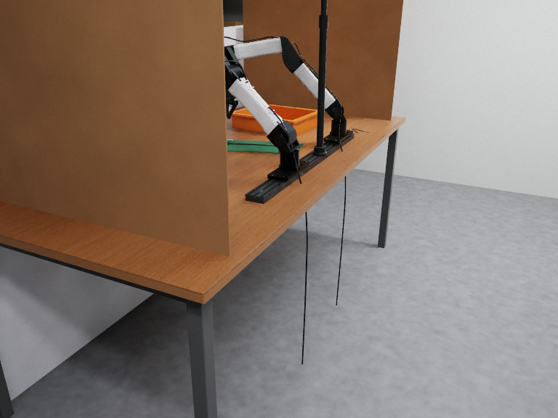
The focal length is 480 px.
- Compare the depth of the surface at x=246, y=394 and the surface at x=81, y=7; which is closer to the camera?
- the surface at x=81, y=7
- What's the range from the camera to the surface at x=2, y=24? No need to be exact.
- around 1.1 m
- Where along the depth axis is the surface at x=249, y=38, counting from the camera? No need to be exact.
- around 2.6 m
